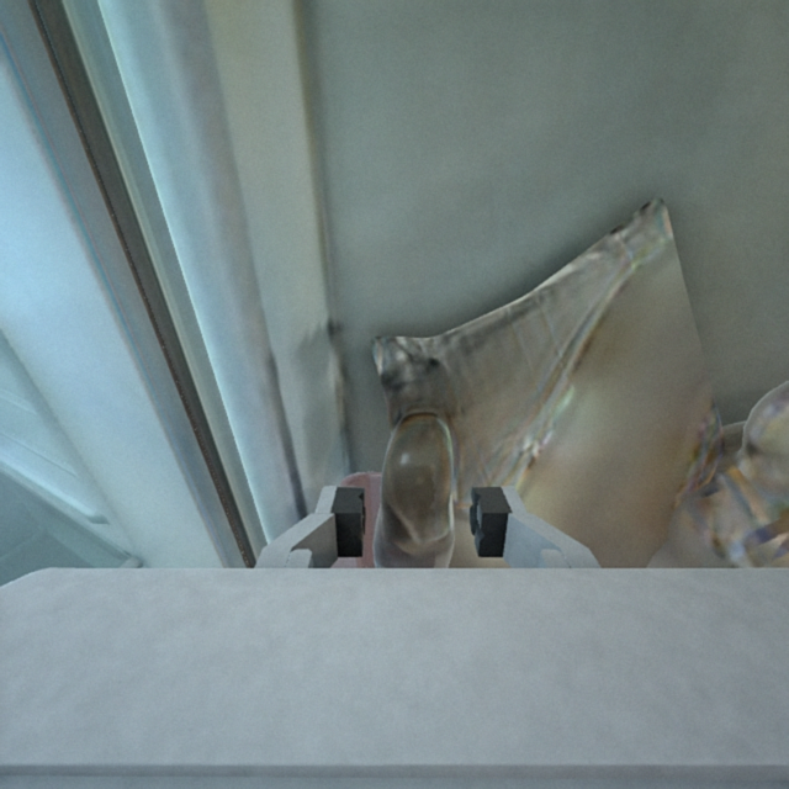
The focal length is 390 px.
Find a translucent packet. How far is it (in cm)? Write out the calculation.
Location: (406, 481)
Edges: (379, 490), (450, 490)
Size in pixels = 450 - 379 = 71 px
Real size ≈ 2.6 cm
Depth = focal length · real size / size in pixels = 390 · 2.6 / 71 = 14.3 cm
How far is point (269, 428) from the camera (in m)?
0.123
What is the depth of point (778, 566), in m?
0.125
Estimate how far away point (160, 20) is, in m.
0.069
